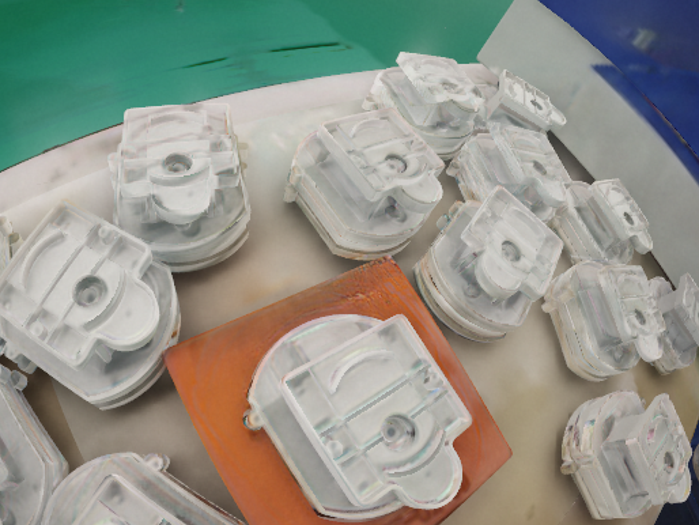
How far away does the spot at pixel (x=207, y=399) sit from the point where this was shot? Roughly 0.12 meters from the viewpoint.
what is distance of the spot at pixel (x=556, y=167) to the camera 0.22 meters.
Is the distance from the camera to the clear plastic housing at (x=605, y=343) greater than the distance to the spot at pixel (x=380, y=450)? Yep.
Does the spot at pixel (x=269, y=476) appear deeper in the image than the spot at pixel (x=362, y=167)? Nope.
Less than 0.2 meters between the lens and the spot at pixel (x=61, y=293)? Yep.
